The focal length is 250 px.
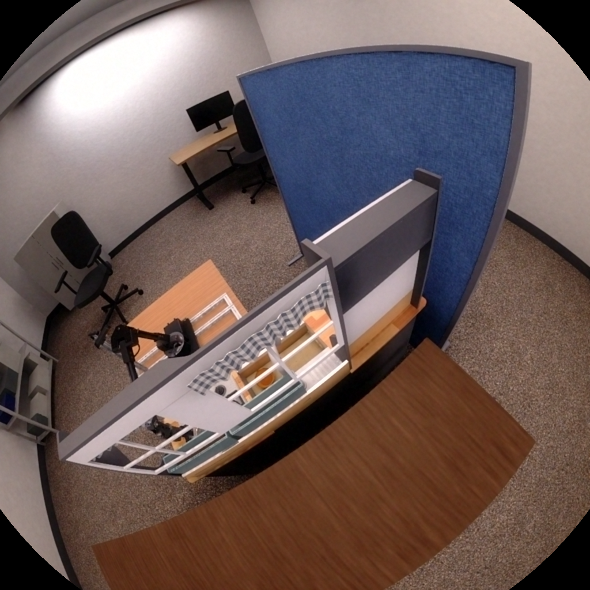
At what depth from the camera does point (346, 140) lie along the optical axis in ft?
2.34

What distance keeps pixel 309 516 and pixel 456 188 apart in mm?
878

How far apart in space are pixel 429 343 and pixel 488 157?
498mm

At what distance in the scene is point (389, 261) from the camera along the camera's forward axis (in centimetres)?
50.7

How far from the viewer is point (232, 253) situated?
2168mm

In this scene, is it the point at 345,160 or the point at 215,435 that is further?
the point at 345,160

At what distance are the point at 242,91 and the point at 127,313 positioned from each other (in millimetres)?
2198

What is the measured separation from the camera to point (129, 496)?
105.9 cm

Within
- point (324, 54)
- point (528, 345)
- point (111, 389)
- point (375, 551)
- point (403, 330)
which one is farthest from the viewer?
point (111, 389)

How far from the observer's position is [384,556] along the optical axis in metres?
0.32

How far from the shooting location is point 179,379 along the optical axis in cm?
34.5

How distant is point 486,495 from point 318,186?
1265 millimetres

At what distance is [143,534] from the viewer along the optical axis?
43.1cm

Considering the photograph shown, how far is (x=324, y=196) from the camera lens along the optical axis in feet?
3.55

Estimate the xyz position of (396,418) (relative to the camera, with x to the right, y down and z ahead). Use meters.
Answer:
(0.250, 0.304, 0.532)

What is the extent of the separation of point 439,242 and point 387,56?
21.43 inches

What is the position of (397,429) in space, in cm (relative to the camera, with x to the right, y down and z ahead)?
(24.8, 32.7, 51.5)

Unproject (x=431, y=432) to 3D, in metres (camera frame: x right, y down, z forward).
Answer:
(0.330, 0.334, 0.483)

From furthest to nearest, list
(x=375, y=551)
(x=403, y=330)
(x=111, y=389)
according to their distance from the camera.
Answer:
(x=111, y=389) → (x=403, y=330) → (x=375, y=551)

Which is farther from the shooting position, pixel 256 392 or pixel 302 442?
pixel 302 442

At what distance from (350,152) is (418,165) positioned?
0.28 m

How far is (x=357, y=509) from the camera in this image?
1.383 feet
